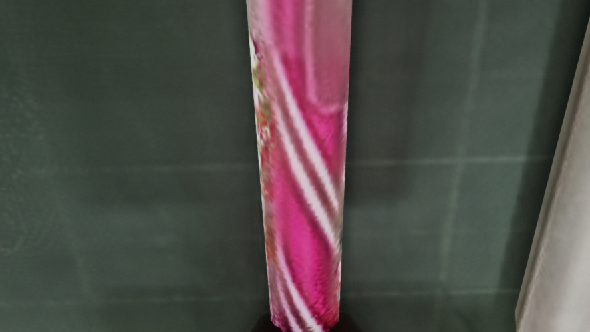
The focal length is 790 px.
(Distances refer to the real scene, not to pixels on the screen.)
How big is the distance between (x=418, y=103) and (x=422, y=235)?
23mm

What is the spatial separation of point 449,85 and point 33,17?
0.155 ft

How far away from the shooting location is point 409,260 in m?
0.11

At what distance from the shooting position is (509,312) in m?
0.12

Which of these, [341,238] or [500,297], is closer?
[341,238]

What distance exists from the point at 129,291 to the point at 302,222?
0.04 metres

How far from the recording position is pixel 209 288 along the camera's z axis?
0.12 m

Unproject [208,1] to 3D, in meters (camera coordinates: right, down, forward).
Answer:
(-0.009, -0.018, 0.084)

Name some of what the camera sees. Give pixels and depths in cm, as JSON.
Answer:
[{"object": "pink striped pen", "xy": [307, 58], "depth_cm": 7.4}]

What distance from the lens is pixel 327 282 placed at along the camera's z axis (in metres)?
0.10

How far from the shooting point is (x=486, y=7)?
85mm

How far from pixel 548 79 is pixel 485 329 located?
0.05 metres

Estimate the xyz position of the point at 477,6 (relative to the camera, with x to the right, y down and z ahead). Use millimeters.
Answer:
(20, -17, 85)

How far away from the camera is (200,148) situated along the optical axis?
3.83 inches

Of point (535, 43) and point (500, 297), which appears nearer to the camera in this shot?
point (535, 43)

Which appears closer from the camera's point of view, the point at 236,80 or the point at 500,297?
the point at 236,80

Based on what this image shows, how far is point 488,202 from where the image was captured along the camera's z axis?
0.10 meters

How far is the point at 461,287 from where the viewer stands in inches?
4.56
